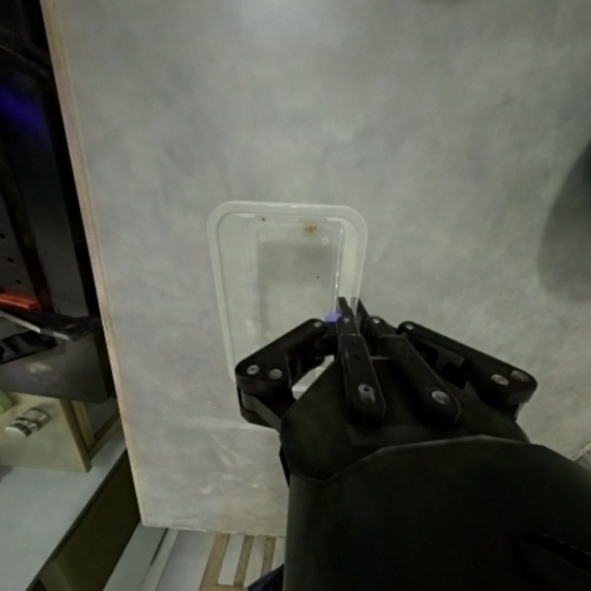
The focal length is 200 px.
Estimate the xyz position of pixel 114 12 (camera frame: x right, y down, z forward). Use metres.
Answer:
(-0.122, -0.195, 0.149)

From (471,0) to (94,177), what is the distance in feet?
1.04

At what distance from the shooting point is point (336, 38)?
14.1 cm

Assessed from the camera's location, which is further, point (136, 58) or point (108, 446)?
point (108, 446)

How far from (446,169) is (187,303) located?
28.8cm

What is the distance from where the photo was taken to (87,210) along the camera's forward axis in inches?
8.02

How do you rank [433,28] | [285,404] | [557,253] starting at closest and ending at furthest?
[285,404] < [433,28] < [557,253]

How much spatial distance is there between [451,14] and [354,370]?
0.25m

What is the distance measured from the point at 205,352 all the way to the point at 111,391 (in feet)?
0.68

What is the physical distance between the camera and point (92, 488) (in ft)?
3.39

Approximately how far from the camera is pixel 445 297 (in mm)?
210

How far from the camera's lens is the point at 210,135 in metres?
0.17

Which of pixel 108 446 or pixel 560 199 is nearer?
pixel 560 199

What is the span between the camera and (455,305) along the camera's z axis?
21.2 cm

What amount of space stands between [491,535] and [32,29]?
368 millimetres

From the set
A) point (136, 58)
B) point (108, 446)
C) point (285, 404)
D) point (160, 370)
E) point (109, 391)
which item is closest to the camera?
point (285, 404)

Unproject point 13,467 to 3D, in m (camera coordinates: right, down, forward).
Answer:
(-1.325, 0.827, 1.068)

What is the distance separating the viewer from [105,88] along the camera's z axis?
166 millimetres

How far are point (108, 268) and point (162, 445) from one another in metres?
0.30

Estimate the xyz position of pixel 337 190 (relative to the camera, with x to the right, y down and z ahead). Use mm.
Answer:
(42, -94, 179)

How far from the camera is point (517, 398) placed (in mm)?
72

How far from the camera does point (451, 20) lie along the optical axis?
0.431ft
